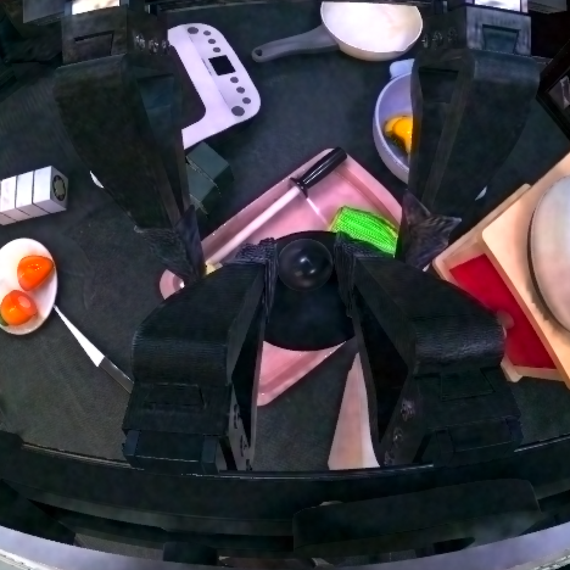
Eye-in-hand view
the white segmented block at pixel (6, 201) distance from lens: 13.1 inches.
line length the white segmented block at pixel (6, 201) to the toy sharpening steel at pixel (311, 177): 12.2 inches.
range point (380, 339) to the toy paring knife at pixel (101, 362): 12.0 inches.
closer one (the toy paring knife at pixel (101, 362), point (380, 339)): Point (380, 339).
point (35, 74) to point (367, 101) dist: 15.9 inches.
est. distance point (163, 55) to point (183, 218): 2.1 inches.
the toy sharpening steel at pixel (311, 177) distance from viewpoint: 13.6 inches.
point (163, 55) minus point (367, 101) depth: -10.8 inches.
